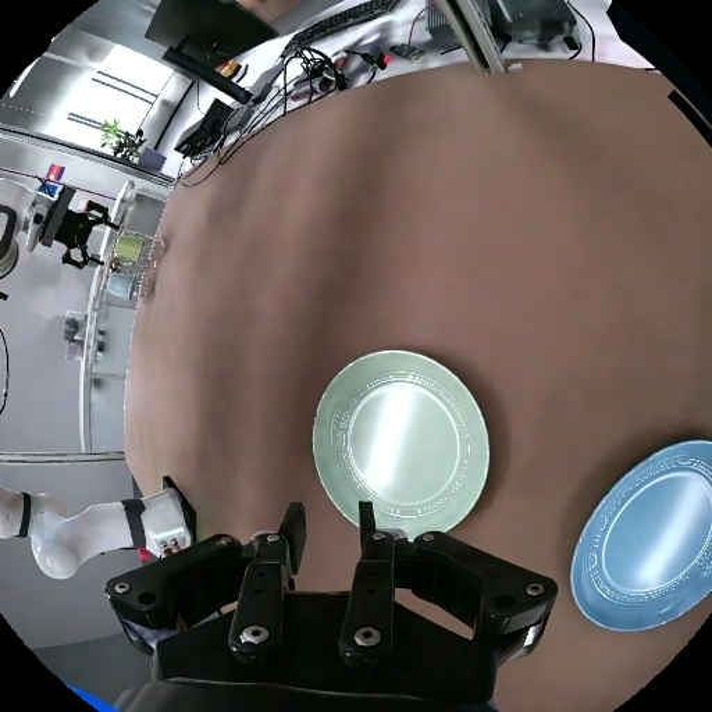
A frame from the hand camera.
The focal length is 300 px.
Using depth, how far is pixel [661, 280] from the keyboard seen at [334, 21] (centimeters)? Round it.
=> 99 centimeters.
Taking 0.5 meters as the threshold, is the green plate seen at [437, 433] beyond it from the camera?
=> No.
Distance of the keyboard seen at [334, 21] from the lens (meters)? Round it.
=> 0.47 meters.
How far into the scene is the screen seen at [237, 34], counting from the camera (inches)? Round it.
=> 16 inches.
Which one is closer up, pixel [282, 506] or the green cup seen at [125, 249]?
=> Pixel [282, 506].
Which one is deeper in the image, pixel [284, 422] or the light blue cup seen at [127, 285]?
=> The light blue cup seen at [127, 285].
